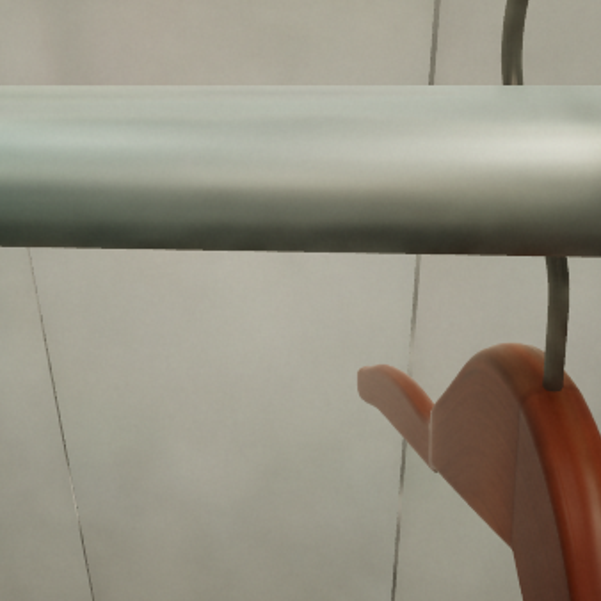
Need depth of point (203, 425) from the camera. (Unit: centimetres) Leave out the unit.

108.4

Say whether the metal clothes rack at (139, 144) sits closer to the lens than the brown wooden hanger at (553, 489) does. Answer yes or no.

yes

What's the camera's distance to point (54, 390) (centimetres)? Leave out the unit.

108.6

